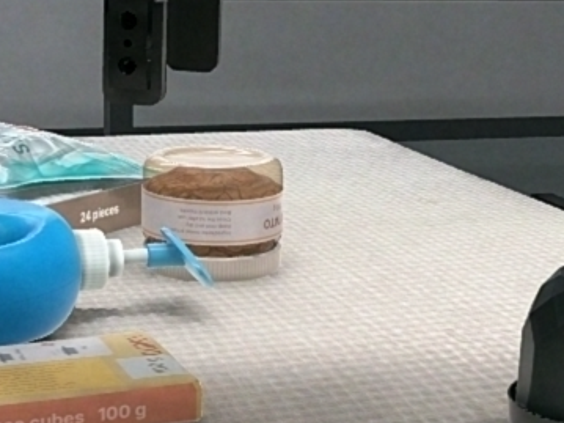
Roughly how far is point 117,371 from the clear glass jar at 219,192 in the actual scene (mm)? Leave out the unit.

233

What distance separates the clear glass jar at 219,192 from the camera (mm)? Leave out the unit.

906

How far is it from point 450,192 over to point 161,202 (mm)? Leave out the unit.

343

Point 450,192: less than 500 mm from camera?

no

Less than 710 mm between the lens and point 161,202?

no

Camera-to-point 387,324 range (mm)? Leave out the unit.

842

